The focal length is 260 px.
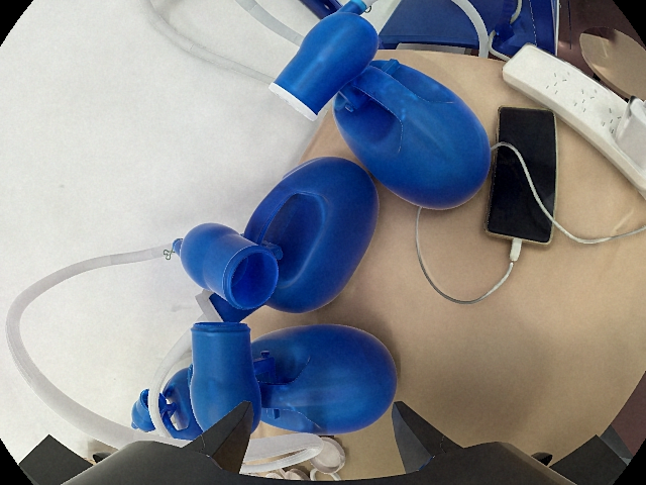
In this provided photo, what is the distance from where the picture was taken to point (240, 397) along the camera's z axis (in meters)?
0.186

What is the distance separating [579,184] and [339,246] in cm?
29.1

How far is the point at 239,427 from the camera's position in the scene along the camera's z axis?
3.45 inches

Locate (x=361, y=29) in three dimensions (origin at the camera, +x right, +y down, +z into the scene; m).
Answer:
(0.035, -0.192, 0.179)

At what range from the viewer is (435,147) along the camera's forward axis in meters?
0.207

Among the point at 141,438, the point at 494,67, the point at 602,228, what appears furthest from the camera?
the point at 494,67

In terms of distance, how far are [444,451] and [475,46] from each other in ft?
1.751

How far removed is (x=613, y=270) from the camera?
5.72 inches

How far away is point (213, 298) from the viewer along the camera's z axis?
10.94 inches

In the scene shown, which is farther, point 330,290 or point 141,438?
point 330,290

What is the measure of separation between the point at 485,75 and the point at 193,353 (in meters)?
0.481

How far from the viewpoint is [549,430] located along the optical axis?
148 mm

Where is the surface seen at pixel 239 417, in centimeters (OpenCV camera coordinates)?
(-3.6, 7.6, 9.1)

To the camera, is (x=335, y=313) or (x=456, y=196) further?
(x=335, y=313)

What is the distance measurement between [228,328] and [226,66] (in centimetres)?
41.4

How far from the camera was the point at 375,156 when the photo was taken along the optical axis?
255 mm

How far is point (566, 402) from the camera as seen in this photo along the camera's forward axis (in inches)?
5.79

